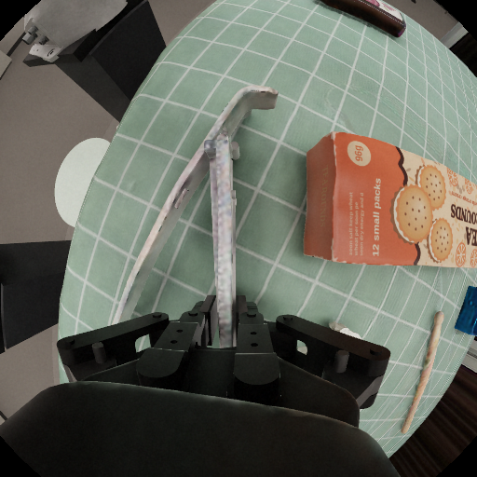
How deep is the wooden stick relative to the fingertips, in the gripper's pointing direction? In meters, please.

~0.015 m

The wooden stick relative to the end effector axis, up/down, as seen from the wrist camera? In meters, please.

down by 0.084 m

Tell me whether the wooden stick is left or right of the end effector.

right

